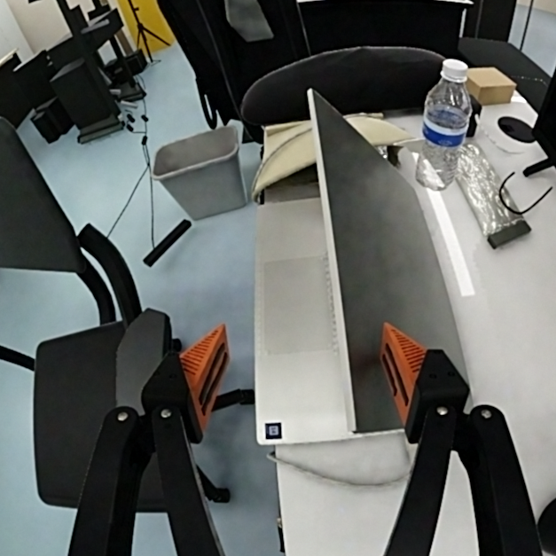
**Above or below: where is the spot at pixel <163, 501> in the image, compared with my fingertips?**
below

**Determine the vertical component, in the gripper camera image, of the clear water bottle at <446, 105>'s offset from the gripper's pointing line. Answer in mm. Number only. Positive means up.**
+176

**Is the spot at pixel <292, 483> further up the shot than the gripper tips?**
no

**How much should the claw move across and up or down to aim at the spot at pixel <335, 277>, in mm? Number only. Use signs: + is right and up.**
+19, +35

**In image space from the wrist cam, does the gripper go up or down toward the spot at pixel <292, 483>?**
down

